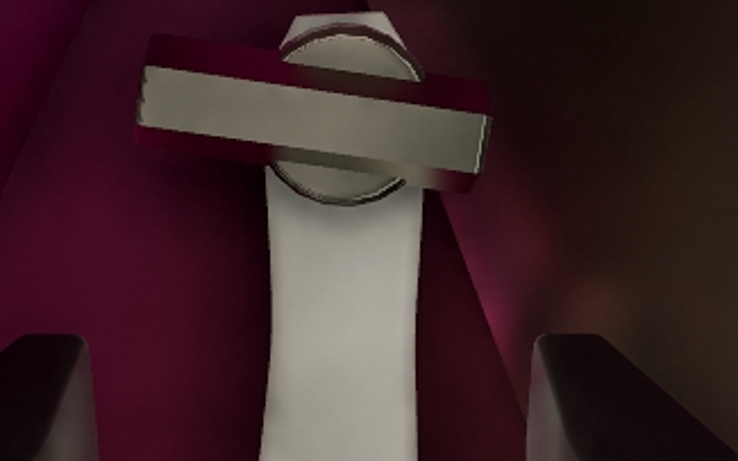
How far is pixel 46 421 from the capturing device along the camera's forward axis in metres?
0.09

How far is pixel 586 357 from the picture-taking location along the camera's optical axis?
0.10 meters

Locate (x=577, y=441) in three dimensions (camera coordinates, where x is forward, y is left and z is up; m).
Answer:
(0.087, -0.011, -0.011)

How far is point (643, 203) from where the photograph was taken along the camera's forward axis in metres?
0.12

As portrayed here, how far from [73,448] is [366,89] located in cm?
2.9

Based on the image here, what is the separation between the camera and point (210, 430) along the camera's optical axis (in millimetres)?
130

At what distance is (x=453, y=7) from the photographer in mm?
121

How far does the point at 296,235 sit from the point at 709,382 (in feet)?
0.12

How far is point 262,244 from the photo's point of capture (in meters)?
0.13

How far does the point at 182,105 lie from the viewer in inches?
4.06

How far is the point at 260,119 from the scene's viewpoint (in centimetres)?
10.4

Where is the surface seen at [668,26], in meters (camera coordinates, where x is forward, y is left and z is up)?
(0.121, -0.022, 0.015)

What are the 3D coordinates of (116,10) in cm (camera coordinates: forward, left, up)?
(12.2, 1.9, 1.7)

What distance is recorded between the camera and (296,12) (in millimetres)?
123

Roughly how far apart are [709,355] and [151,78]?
5.1cm
